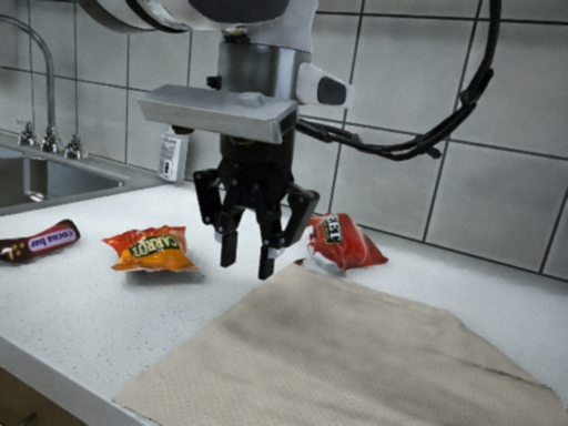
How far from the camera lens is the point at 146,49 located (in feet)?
3.42

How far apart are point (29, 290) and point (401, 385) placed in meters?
0.41

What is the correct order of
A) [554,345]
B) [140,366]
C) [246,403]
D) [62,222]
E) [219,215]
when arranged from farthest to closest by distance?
[62,222] > [554,345] > [219,215] > [140,366] > [246,403]

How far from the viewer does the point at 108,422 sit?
33.9 centimetres

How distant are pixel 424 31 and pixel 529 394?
0.60 m

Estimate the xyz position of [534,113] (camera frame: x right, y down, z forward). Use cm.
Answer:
(41.2, -16.4, 69.0)

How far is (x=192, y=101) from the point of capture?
12.91 inches

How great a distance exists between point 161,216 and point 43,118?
78.0 centimetres

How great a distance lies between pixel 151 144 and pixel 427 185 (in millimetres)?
701

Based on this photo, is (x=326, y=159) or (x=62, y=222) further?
(x=326, y=159)

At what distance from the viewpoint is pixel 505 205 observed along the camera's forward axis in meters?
0.74

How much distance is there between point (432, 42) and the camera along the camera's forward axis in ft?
2.44

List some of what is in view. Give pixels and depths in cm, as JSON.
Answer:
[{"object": "orange snack bag", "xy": [133, 256], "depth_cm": 50.8}, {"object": "faucet spout", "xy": [41, 43], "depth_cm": 107.3}, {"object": "red snack bag", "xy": [347, 242], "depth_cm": 63.0}, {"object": "brown chocolate bar", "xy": [34, 243], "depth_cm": 55.0}, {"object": "soap bottle", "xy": [174, 173], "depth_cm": 100.0}]

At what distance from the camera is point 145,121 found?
1.09 m

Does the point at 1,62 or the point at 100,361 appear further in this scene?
the point at 1,62

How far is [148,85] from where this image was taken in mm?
1064

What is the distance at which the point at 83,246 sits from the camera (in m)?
0.61

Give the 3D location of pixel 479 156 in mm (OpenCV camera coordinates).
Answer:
(347, -99, 741)
